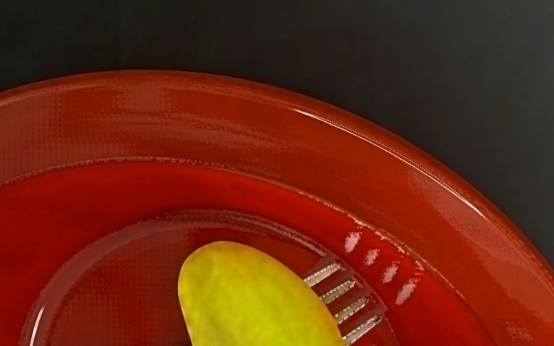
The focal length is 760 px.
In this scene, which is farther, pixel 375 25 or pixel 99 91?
pixel 375 25

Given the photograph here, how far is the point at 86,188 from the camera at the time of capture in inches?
6.15

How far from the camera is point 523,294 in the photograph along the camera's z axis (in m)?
0.129

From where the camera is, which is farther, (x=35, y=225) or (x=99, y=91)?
(x=35, y=225)

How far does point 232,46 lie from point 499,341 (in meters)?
0.089

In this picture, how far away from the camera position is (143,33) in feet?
0.585

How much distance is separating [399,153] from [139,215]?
8.1cm

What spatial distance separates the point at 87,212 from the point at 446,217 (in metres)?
0.086

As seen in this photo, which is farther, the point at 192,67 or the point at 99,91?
the point at 192,67

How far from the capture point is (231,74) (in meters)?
0.178

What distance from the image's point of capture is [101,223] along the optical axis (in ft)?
0.602

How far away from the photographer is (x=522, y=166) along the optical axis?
0.176 meters

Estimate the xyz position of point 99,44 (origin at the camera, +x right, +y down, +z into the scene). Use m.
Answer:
(-0.041, -0.030, 0.180)

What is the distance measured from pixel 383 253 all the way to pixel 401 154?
0.111 ft

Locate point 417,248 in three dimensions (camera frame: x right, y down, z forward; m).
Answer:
(0.024, 0.013, 0.130)

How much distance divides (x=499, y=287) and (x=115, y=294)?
0.102 m

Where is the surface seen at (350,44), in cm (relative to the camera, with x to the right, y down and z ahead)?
(1.7, -2.9, 17.4)

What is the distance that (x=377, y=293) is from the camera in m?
0.183

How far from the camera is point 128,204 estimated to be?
17.6 centimetres

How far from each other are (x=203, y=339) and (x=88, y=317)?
0.065 meters

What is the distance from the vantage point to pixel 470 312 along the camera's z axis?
0.133m
